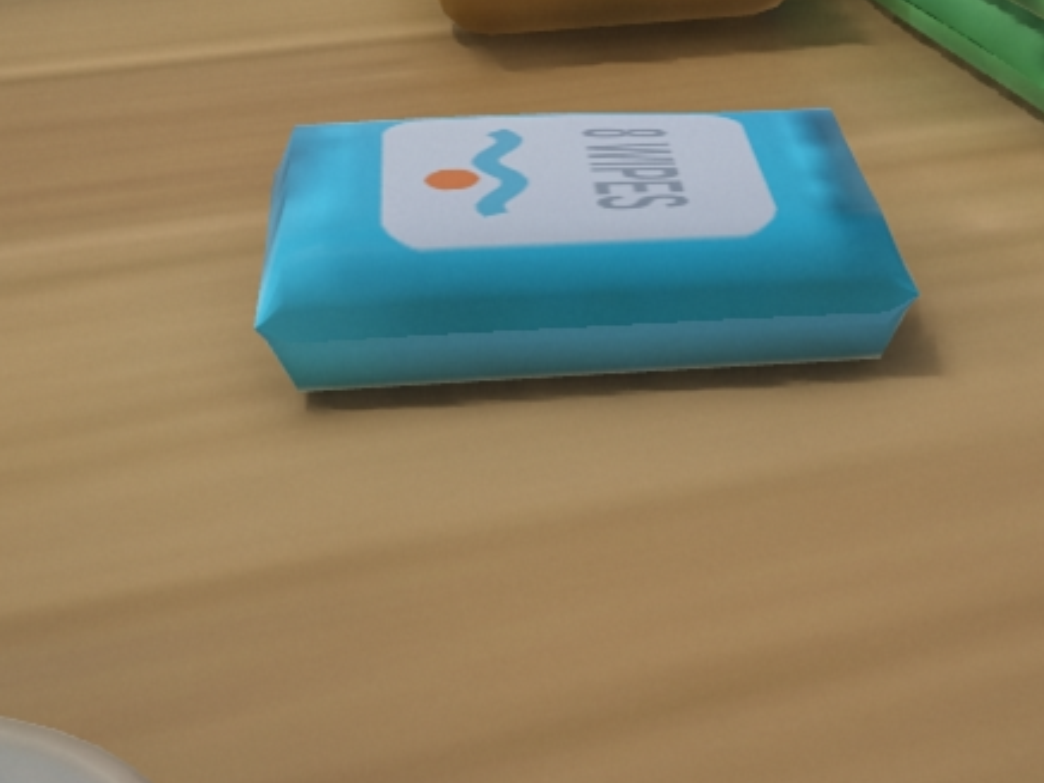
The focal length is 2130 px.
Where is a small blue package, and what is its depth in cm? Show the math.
Position in the image: (580, 262)
Opposite edges: (263, 260), (888, 224)
Size in pixels = √((888 - 263)² + (260 - 224)²) = 626 px
Real size ≈ 7.9 cm
Depth = focal length × real size / size in pixels = 2130 × 7.9 / 626 = 26.9 cm
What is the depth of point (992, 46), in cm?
37.6
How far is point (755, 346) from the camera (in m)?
0.278
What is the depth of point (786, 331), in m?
0.278
